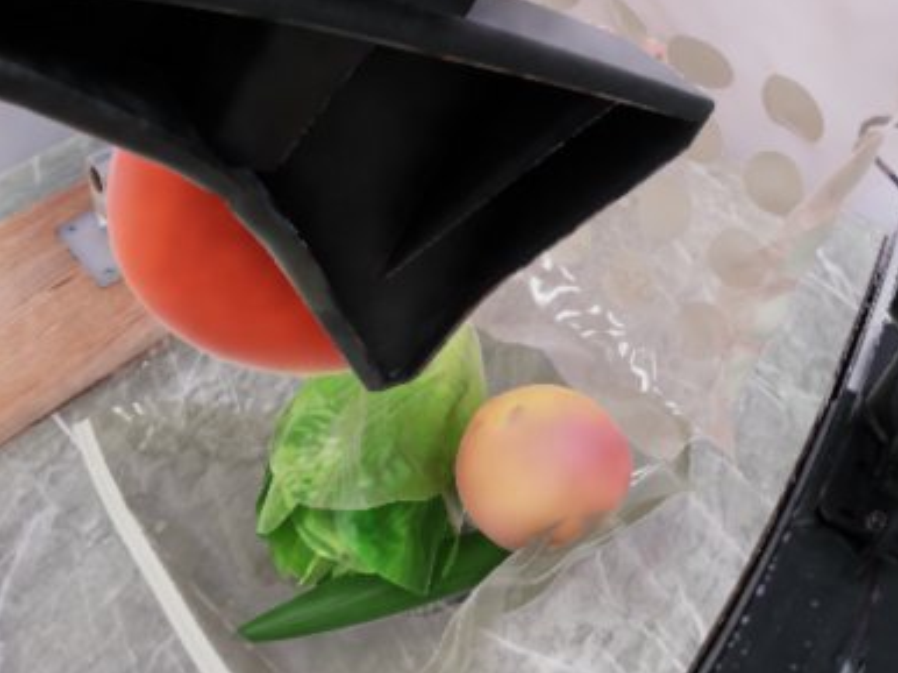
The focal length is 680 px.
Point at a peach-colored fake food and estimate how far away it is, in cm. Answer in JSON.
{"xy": [510, 462], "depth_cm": 26.0}
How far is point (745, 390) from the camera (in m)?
0.42
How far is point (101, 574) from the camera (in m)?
0.28
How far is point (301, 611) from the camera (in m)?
0.25
